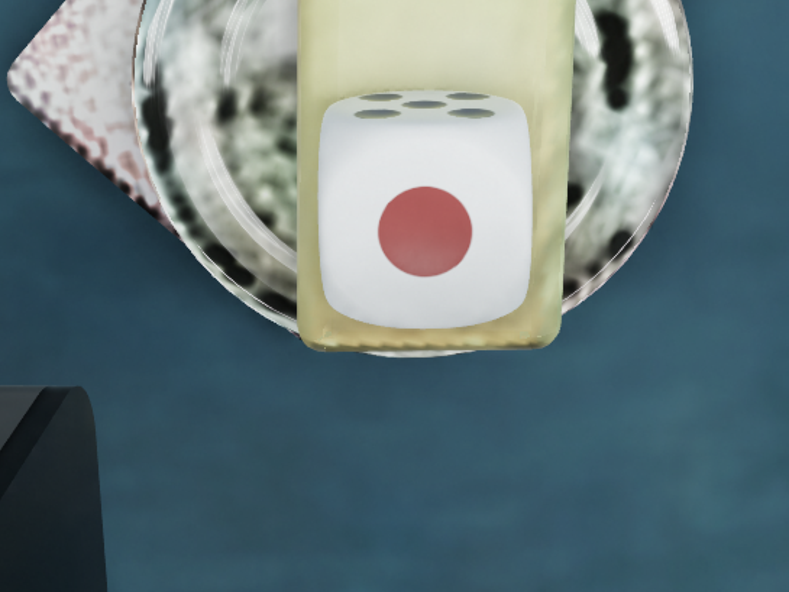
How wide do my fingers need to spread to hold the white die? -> 1.7 centimeters.
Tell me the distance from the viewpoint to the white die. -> 10.2 centimeters.
